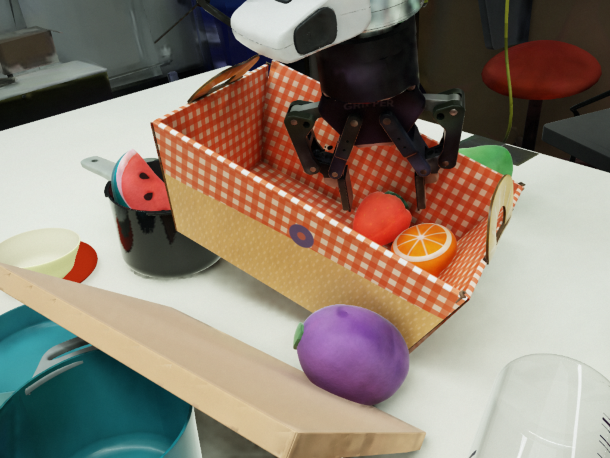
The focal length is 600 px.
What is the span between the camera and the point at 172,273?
575 mm

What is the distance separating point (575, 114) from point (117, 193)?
0.871 m

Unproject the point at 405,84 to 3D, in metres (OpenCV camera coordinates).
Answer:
(0.072, -0.103, 0.426)

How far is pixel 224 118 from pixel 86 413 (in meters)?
0.265

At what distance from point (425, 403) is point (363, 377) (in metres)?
0.070

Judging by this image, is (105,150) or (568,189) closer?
(568,189)

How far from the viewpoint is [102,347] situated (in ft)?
1.032

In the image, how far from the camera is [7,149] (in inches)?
36.17

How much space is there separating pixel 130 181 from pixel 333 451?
14.49 inches

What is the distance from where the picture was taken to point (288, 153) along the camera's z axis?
23.20 inches

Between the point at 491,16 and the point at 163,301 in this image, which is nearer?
the point at 163,301

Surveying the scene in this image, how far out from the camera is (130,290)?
57.4 cm

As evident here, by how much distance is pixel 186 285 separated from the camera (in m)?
0.573

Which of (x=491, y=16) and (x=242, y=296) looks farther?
(x=491, y=16)

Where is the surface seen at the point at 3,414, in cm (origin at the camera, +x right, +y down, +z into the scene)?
(-17.2, 10.6, 34.0)

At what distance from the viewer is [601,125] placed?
97.0cm

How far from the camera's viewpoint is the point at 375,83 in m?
0.415
